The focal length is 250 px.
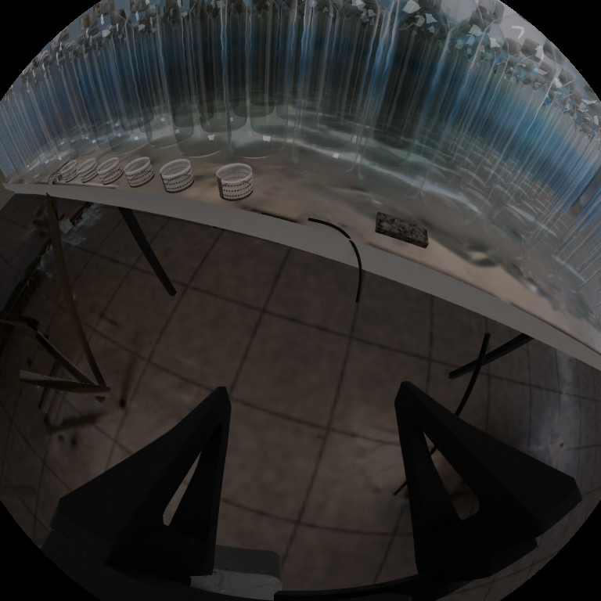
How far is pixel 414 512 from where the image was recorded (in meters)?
0.06

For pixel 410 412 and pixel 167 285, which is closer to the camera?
pixel 410 412

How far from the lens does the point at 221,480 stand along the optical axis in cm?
7.5

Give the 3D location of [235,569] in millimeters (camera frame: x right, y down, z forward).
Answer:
(-192, 792, 401)

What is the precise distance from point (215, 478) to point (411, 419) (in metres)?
0.08

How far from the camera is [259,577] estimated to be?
15.07 inches

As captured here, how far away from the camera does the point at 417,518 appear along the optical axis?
5.8 cm

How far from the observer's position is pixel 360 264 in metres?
0.20

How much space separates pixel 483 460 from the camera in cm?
3.9

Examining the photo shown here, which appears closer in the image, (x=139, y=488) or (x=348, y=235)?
(x=139, y=488)

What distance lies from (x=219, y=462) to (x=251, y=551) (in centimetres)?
93.7

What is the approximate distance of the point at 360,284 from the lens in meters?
0.20

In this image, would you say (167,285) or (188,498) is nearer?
(188,498)

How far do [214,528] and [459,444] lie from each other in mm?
89

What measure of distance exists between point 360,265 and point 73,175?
0.42 meters

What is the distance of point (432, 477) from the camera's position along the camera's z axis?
0.215 feet

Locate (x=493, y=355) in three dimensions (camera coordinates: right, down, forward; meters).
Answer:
(0.728, 0.208, 0.725)
